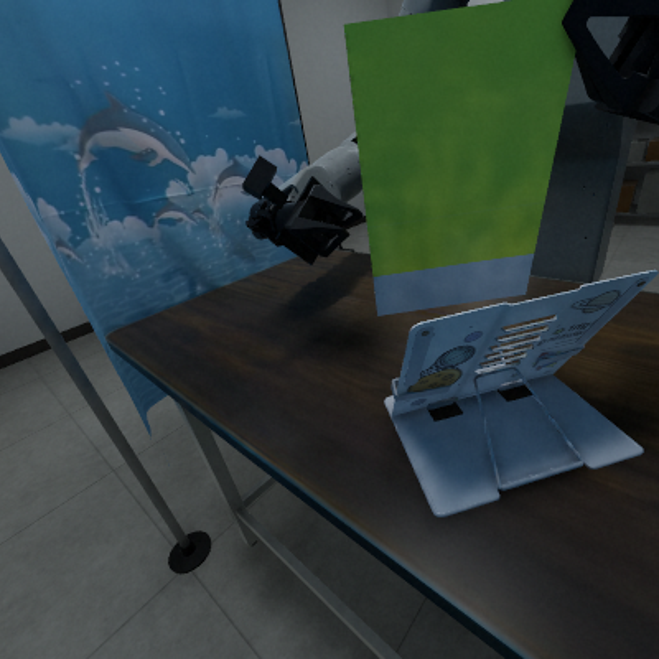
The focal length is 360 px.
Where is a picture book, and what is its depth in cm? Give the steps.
Pixel: (434, 162)
Opposite edges: (457, 8), (491, 299)
Apparent size = √((491 − 457)² + (299 − 8)²) = 293 px
Actual size ≈ 24.2 cm
Depth = focal length × actual size ÷ apparent size = 360 × 24.2 ÷ 293 = 29.7 cm
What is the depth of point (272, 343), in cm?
59.9
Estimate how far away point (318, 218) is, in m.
0.508
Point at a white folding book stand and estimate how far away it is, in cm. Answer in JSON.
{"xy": [559, 439], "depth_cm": 35.6}
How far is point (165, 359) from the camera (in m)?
0.593
